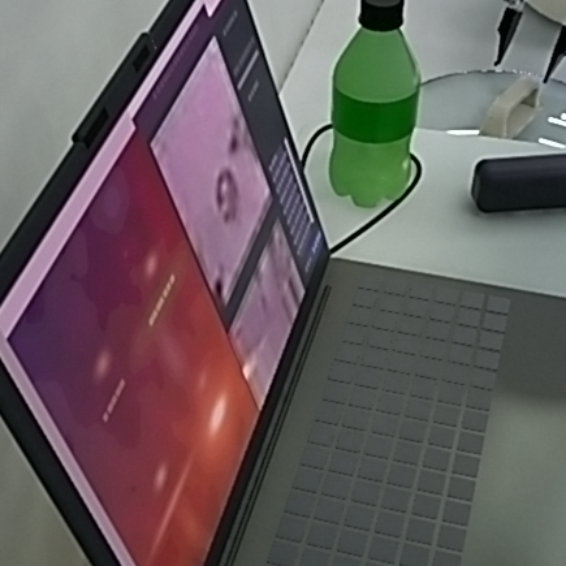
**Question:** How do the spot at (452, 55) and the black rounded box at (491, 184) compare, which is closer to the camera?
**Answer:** the black rounded box at (491, 184)

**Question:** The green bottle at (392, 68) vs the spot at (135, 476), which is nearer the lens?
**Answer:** the spot at (135, 476)

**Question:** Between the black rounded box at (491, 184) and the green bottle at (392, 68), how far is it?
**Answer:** around 122 mm

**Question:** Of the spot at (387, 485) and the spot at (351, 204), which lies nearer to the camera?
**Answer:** the spot at (387, 485)

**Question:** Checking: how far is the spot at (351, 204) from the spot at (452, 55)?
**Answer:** around 631 mm

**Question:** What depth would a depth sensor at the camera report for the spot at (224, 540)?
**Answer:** around 671 mm

